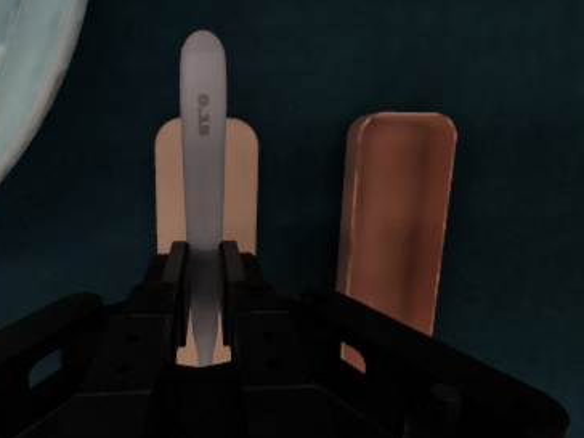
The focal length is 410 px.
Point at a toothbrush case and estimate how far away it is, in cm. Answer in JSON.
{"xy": [387, 263], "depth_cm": 21.8}
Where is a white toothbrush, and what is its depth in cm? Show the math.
Location: (204, 225)
Edge pixels: (184, 198), (224, 198)
Span in pixels = 224 - 184 = 40 px
True span ≈ 1.4 cm
Depth = focal length · true span / span in pixels = 410 · 1.4 / 40 = 14.3 cm
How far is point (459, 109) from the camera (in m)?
0.21
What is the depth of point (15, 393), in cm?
8.5
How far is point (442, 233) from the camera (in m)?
0.19
